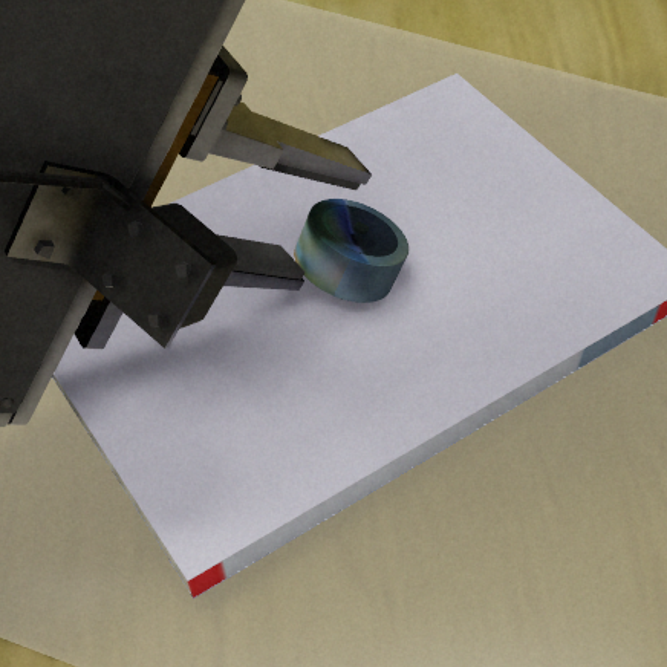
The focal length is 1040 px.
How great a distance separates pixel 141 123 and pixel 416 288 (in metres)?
0.144

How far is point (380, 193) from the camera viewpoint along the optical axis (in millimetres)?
406

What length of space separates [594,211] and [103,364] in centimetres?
19.0

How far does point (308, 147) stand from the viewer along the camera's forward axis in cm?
31.8

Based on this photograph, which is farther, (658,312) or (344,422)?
(658,312)

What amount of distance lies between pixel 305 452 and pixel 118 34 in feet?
0.474

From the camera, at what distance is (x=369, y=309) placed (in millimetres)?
368

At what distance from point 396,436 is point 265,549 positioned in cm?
5.5

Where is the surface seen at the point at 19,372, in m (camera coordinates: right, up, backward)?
(-0.088, -0.011, -0.293)

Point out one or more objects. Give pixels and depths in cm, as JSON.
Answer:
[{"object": "tape roll", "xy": [364, 260], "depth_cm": 34.8}]

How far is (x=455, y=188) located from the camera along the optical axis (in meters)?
0.406

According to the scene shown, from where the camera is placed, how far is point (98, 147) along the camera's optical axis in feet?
0.838

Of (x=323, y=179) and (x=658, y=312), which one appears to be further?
(x=658, y=312)

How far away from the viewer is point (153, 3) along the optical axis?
0.237 metres

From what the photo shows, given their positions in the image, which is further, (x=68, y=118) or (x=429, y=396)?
(x=429, y=396)

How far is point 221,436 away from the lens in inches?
13.21

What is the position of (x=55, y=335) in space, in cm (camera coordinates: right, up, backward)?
(-7.7, -0.1, -29.0)

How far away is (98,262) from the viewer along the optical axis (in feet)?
0.879
